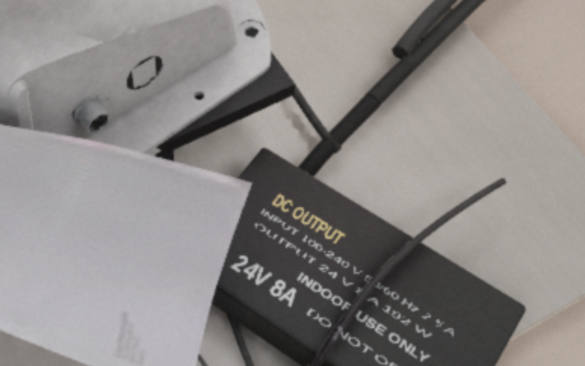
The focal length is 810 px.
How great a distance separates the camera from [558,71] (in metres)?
0.596

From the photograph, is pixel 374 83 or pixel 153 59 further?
pixel 374 83

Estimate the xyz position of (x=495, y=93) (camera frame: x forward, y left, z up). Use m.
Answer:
(0.564, -0.137, 0.061)

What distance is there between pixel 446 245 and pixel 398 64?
12.8cm

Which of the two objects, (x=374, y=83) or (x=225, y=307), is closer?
(x=225, y=307)

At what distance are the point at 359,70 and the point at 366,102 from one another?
0.134 feet

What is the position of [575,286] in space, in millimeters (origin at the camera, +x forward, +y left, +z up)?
(497, -166, -61)

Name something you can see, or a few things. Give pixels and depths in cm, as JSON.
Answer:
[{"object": "power supply", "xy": [413, 316], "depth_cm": 44.1}]

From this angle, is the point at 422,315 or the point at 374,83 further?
the point at 374,83

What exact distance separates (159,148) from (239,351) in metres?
0.122

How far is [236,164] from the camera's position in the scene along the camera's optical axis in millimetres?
516

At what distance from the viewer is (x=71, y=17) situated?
0.362 meters

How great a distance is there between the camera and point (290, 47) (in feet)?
1.861

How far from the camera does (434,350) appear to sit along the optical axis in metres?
0.433

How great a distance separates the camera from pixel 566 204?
0.525 meters

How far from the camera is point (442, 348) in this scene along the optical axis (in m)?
0.434

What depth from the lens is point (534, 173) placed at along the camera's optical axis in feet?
1.753

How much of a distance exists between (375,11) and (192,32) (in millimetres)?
205
